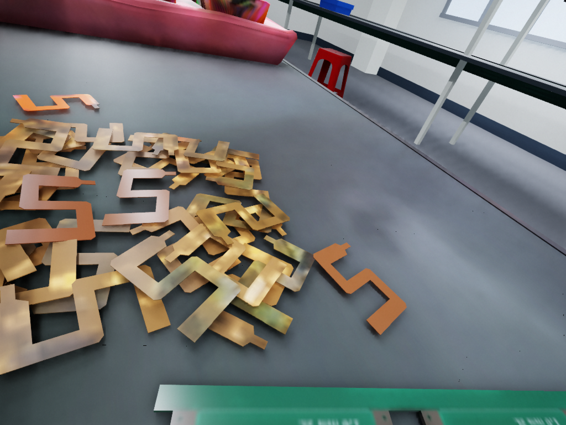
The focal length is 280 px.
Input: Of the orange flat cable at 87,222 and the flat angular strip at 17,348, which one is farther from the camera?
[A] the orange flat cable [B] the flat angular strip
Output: [A] the orange flat cable
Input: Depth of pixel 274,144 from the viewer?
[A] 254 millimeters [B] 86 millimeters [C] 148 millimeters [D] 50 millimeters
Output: [C] 148 millimeters
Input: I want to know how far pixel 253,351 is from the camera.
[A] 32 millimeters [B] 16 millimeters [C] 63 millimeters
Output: [C] 63 millimeters
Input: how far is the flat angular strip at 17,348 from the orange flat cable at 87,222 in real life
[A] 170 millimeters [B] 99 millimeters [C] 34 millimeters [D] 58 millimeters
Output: [C] 34 millimeters
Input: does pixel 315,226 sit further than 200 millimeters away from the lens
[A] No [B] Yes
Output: [A] No
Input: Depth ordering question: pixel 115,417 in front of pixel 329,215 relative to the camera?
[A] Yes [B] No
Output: [A] Yes
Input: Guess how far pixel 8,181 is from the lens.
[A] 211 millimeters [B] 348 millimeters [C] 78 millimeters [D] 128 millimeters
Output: [C] 78 millimeters
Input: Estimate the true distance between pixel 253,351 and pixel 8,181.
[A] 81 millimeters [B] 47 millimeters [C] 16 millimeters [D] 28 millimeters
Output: [A] 81 millimeters
